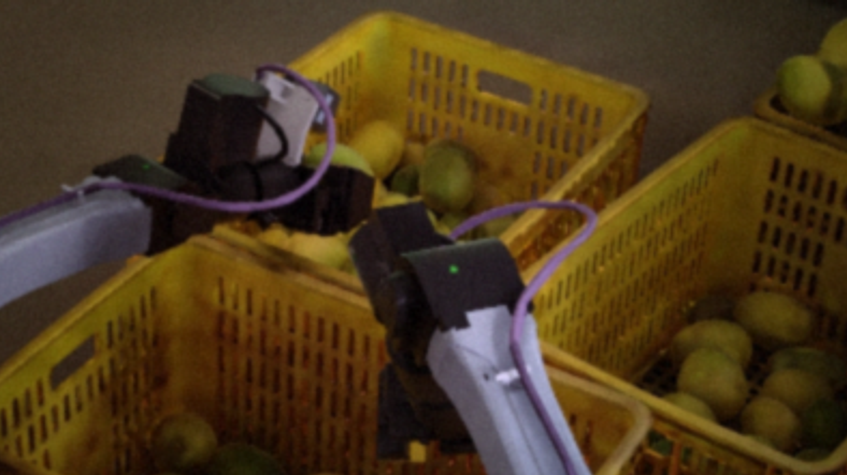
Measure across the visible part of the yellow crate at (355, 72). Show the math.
True span: about 38.1 cm
Edge pixels: (296, 60), (638, 167)
Span in pixels = sqrt((638 - 296)^2 + (167 - 60)^2) = 358 px
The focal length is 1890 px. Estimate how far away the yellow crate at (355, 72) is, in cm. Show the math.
Distance = focal length * true span / span in pixels = 1890 * 38.1 / 358 = 201.1 cm
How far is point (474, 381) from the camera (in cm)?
116.4
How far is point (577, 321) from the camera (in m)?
1.832
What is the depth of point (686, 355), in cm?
198.8
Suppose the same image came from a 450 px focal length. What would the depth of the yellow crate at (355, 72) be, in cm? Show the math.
Distance = focal length * true span / span in pixels = 450 * 38.1 / 358 = 47.9 cm
